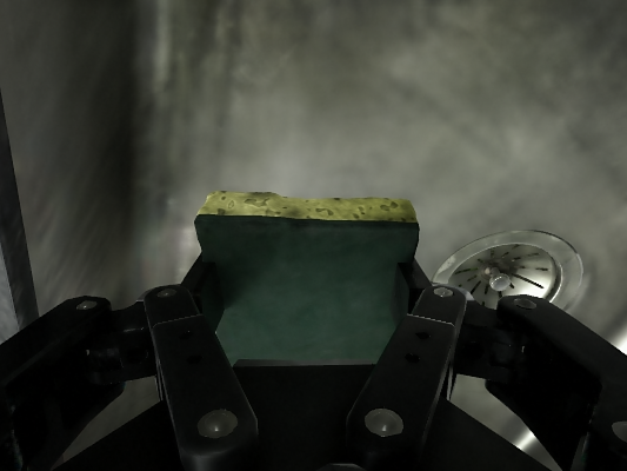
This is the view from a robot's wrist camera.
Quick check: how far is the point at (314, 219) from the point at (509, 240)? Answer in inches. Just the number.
8.8
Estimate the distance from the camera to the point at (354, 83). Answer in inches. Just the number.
9.5
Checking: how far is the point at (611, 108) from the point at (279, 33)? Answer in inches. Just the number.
7.6
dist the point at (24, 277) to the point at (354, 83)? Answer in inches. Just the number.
7.2
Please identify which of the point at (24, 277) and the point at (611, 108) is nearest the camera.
point at (24, 277)
